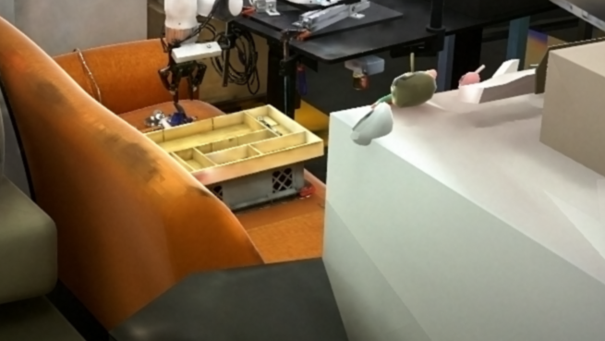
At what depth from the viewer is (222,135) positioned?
4.215 meters

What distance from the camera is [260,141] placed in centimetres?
408.2

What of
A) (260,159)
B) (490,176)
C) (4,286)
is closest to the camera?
(490,176)

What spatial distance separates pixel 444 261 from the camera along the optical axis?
273.3 cm

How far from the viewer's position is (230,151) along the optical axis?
4.044 m

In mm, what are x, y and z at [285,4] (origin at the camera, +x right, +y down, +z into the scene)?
(-50, -499, 4596)

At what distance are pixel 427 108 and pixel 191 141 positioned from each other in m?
1.275

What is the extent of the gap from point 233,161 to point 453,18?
97.5cm

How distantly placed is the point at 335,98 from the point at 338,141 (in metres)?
3.112

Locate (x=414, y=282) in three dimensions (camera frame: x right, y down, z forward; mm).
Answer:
(207, 207, 2832)

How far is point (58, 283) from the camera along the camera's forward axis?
14.966 feet

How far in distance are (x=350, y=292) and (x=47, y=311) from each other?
957 millimetres

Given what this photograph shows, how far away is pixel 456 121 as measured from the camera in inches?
117.00

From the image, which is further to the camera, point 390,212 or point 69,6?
point 69,6

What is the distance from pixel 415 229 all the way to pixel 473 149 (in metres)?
0.191

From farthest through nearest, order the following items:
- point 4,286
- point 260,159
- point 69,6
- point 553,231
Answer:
point 69,6, point 260,159, point 4,286, point 553,231

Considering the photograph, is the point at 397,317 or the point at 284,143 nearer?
the point at 397,317

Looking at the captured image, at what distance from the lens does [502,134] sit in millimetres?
2920

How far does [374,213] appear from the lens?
291.0 cm

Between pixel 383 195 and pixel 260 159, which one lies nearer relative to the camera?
pixel 383 195

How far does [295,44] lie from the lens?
4.351 meters

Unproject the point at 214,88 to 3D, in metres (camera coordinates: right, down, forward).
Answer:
(-0.327, -0.307, 5.711)

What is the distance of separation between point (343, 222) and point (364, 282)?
0.415 ft
